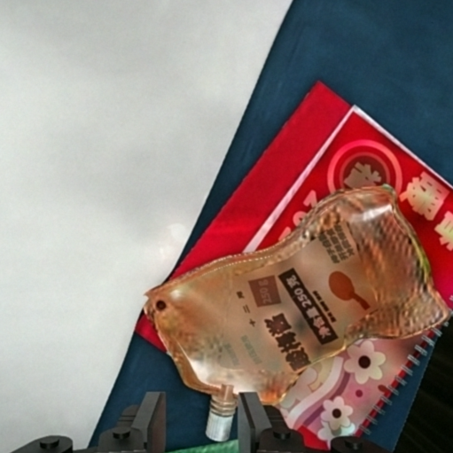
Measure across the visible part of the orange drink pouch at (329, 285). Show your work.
Real size ≈ 17.8 cm
Edges: (174, 362), (420, 242)
Size in pixels = √((420 − 174)² + (362 − 242)²) = 274 px
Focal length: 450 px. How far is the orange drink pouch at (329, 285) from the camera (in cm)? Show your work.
Distance from the camera = focal length × real size / size in pixels = 450 × 17.8 / 274 = 29.2 cm
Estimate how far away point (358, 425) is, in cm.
31.4
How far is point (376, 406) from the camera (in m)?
0.313
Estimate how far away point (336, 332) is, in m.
0.298
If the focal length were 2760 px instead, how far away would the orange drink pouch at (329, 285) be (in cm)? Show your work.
Distance from the camera = focal length × real size / size in pixels = 2760 × 17.8 / 274 = 179.3 cm
